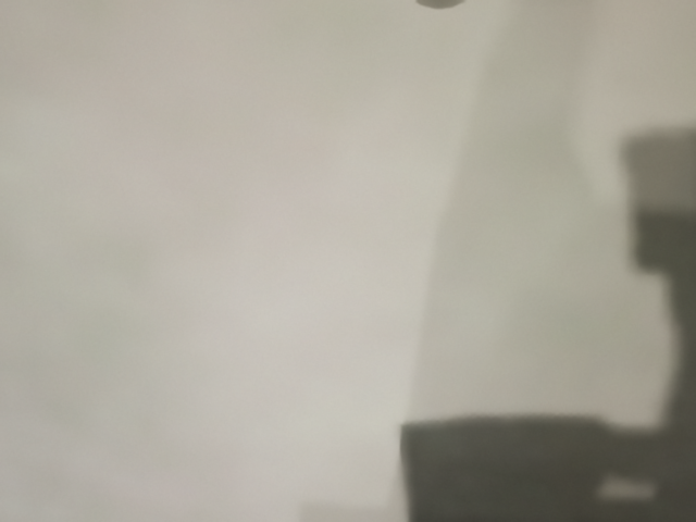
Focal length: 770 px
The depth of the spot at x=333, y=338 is 17.1 centimetres.
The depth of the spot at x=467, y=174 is 14.8 centimetres.
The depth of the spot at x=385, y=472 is 19.4 centimetres.
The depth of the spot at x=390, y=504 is 20.0 centimetres.
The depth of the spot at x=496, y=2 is 13.1 centimetres.
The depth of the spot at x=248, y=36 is 13.5 centimetres.
